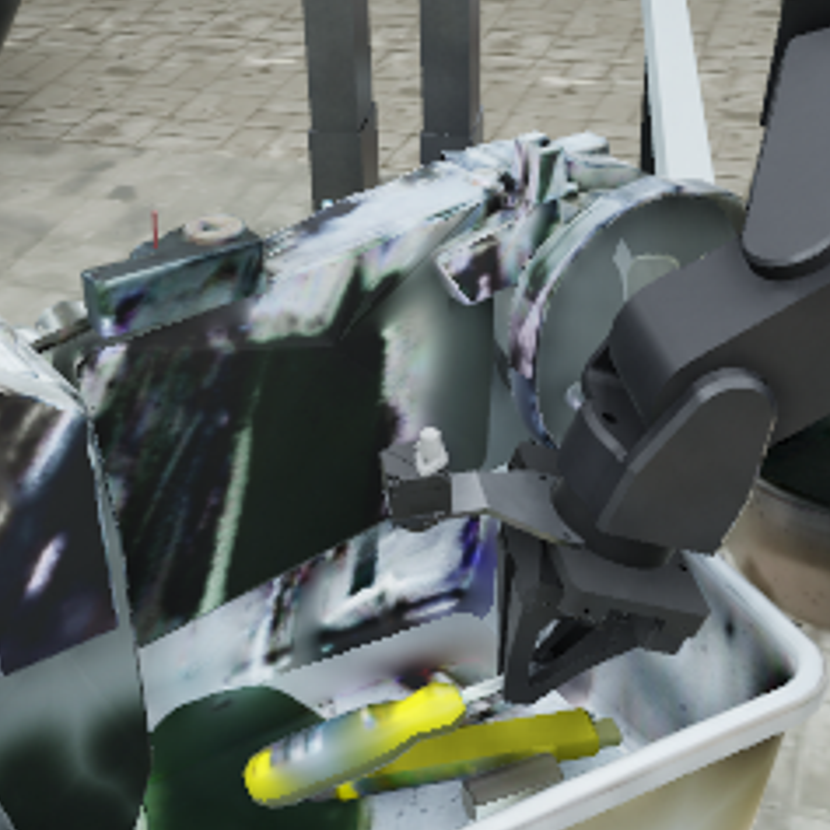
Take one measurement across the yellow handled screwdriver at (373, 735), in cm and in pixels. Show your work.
True size ≈ 12.1 cm
Edges: (248, 786), (500, 685)
Size in the image = √((500 - 248)² + (786 - 685)²) = 271 px
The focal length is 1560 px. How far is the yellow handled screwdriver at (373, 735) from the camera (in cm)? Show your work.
Distance = focal length · true size / size in the image = 1560 · 12.1 / 271 = 69.7 cm
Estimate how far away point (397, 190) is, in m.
0.70
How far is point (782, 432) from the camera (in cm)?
60.9
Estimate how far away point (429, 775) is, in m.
0.76
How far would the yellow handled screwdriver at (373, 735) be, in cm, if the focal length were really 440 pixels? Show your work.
Distance = focal length · true size / size in the image = 440 · 12.1 / 271 = 19.6 cm
